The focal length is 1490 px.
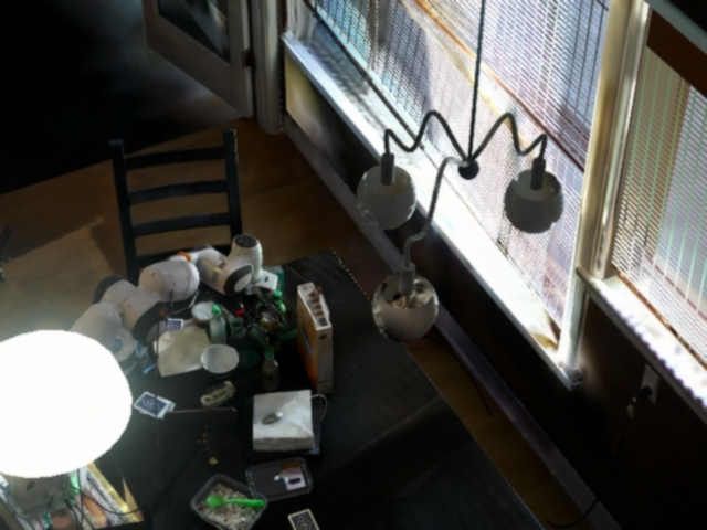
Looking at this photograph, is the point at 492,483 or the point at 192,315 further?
the point at 192,315

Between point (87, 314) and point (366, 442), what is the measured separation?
960 millimetres

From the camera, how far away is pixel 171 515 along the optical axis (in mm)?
4127

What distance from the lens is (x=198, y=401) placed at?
442.1cm

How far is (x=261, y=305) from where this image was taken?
465.9 cm

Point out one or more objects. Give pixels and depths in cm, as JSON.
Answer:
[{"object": "bottle", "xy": [268, 366], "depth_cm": 437.8}, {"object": "chair", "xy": [192, 187], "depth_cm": 496.8}, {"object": "orange carton", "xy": [308, 337], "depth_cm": 436.5}, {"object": "white block", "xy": [299, 436], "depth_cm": 422.1}]

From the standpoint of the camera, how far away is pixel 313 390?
4459 mm

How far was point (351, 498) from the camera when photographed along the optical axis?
4.176m

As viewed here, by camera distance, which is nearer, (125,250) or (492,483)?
(492,483)

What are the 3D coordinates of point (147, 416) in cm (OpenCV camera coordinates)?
(-60.5, 44.6, 437.6)

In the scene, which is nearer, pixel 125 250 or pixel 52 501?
pixel 52 501

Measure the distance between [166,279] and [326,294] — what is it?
936mm

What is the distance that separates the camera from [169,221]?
5.022m

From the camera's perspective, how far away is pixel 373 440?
14.195 feet

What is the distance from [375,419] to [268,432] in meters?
0.339

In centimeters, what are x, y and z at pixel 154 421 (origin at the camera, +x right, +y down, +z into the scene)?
(-58.4, 45.8, 436.5)

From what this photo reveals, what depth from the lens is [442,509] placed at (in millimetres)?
4154

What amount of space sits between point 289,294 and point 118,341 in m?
0.569
